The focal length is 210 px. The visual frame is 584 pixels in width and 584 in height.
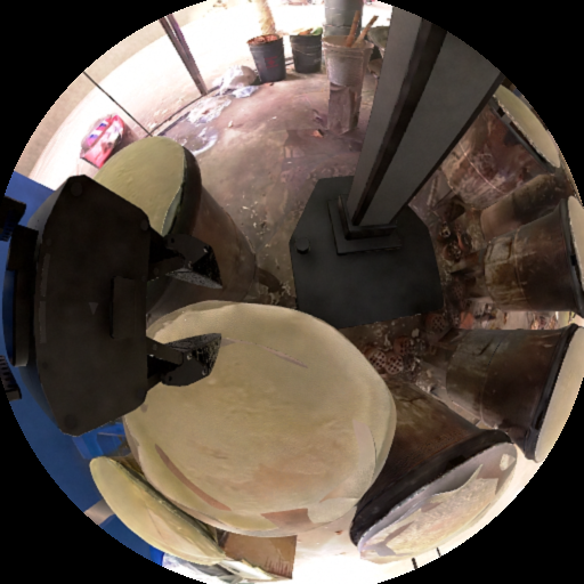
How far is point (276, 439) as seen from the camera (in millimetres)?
201

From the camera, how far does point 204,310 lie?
238 mm

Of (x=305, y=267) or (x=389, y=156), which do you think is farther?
(x=305, y=267)

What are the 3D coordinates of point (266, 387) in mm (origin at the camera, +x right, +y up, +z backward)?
(-28, -104, -212)

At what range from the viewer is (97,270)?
0.046m

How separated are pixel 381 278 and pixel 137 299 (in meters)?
0.749

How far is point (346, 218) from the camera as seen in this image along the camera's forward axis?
631mm

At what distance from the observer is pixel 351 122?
102.5cm

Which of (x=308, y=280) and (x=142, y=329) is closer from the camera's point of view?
(x=142, y=329)

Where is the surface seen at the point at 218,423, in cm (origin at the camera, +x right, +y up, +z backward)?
(-8.8, -15.8, -20.6)

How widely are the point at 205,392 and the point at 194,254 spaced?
169 mm

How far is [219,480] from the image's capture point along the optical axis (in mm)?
196

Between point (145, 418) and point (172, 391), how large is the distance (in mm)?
87

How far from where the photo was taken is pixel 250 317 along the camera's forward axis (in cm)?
23.4

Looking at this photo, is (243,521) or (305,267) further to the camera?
(305,267)

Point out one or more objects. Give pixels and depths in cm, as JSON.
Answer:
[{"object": "bucket", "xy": [342, 70], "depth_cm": 58.0}, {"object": "pale yellow disc", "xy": [218, 436], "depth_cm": 20.4}, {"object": "round disc", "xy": [289, 527], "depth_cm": 18.6}]

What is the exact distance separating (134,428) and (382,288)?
788mm

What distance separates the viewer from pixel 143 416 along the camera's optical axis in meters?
0.215
